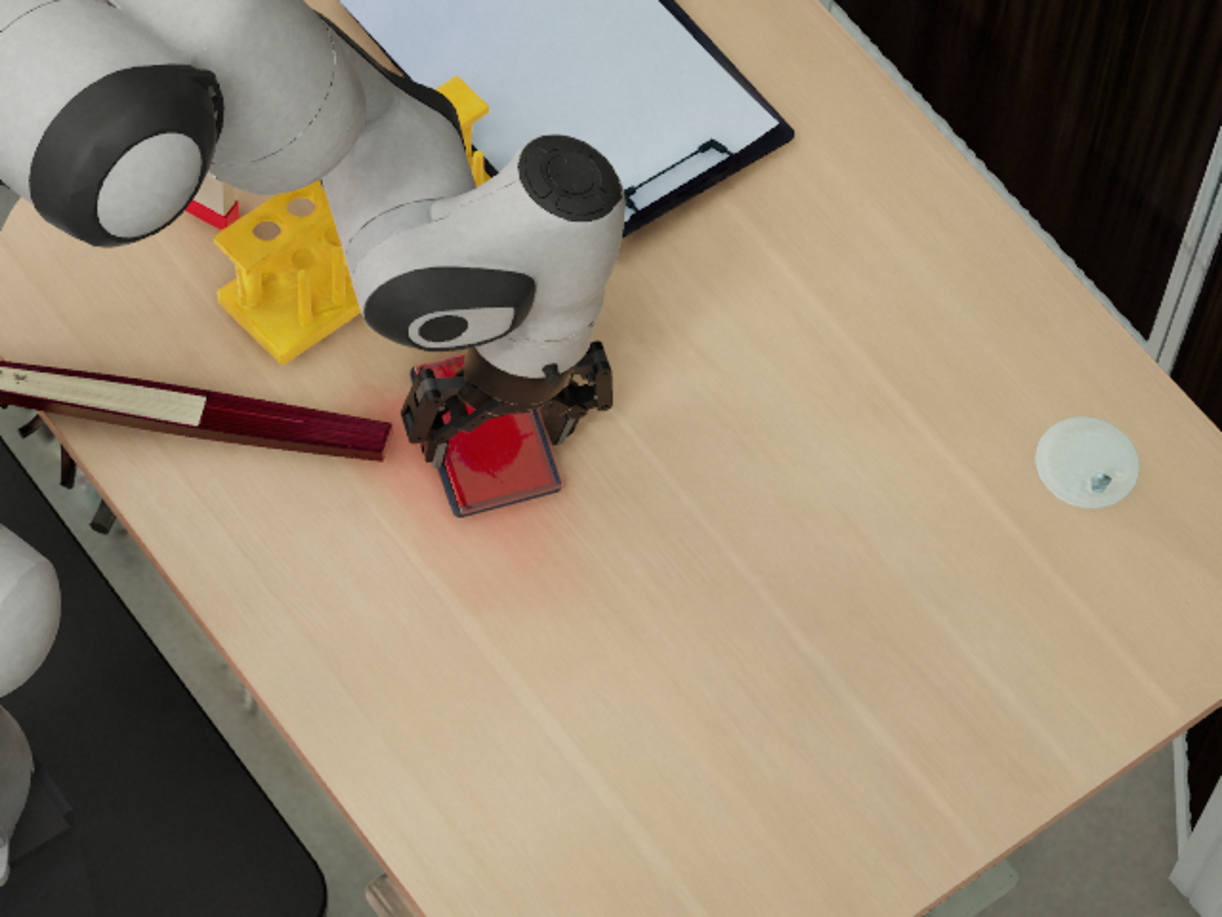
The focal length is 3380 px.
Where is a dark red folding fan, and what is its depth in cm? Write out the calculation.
Position in the image: (105, 402)
Edges: (190, 437), (198, 388)
Span in pixels = sqrt((198 - 190)^2 + (437 - 388)^2) = 50 px
True span ≈ 3.6 cm
Distance = focal length * true span / span in pixels = 3380 * 3.6 / 50 = 243.4 cm
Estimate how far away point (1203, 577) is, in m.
2.42
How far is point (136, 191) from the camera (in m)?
1.79
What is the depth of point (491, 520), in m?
2.41
